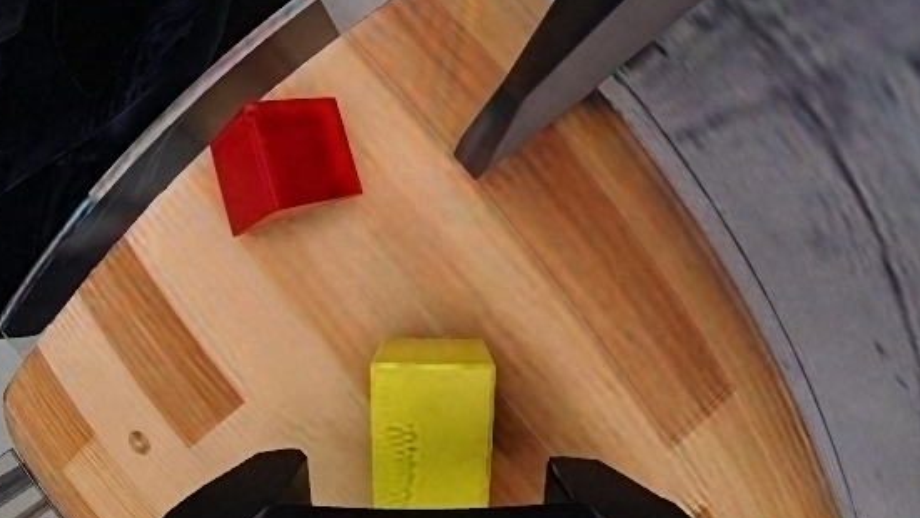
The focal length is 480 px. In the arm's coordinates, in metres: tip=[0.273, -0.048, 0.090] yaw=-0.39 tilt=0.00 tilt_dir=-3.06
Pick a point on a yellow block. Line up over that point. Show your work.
Yellow block: pixel (419, 381)
Spot straight below the gripper: (428, 486)
Gap right in the picture ≈ -0.001 m
Gap up in the picture ≈ 0.027 m
Picture right, in the arm's axes = (cos(yaw), sin(yaw)) = (cos(-0.39), sin(-0.39)) = (0.925, -0.380)
Picture up, in the arm's axes = (-sin(yaw), cos(yaw)) = (0.380, 0.925)
Move = gap right * picture right + gap up * picture up = -0.001 * (0.925, -0.380) + 0.027 * (0.380, 0.925) = (0.009, 0.025) m
New position = tip + move = (0.273, -0.048) + (0.009, 0.025) = (0.282, -0.023) m
Distance to move = sqrt(0.009^2 + 0.025^2) = 0.027 m
Lined up to begin with (within 0.02 m)? 0.027 >= 0.02, so no
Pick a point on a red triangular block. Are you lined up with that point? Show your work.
Red triangular block: pixel (269, 152)
Spot straight below the gripper: (428, 486)
Gap right in the picture ≈ -0.038 m
Gap up in the picture ≈ 0.079 m
Picture right, in the arm's axes = (cos(yaw), sin(yaw)) = (cos(-0.39), sin(-0.39)) = (0.925, -0.380)
Picture up, in the arm's axes = (-sin(yaw), cos(yaw)) = (0.380, 0.925)
Move = gap right * picture right + gap up * picture up = -0.038 * (0.925, -0.380) + 0.079 * (0.380, 0.925) = (-0.005, 0.088) m
New position = tip + move = (0.273, -0.048) + (-0.005, 0.088) = (0.268, 0.040) m
Distance to move = sqrt((-0.005)^2 + 0.088^2) = 0.088 m
Lined up (within 0.02 m)? 0.088 >= 0.02, so no
